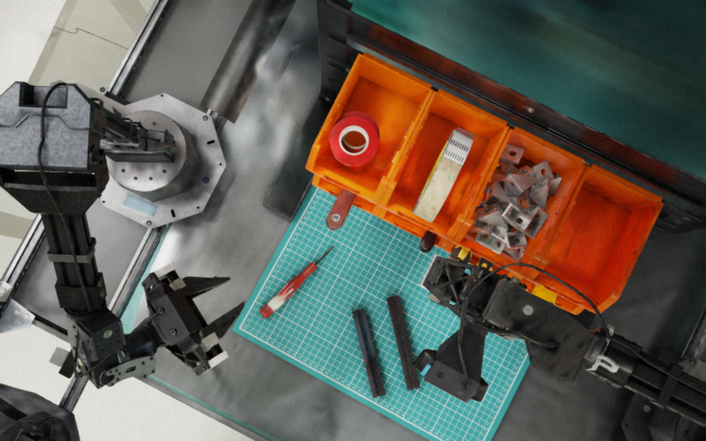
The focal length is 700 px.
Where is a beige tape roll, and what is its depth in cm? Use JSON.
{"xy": [455, 151], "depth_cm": 82.5}
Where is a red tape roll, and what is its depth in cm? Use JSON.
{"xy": [346, 156], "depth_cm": 86.1}
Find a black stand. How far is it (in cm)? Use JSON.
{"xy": [687, 216], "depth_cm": 87.6}
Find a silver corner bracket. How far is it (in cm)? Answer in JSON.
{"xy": [495, 211], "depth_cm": 88.0}
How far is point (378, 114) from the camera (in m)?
0.941
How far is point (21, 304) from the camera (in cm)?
112.9
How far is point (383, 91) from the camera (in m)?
0.943
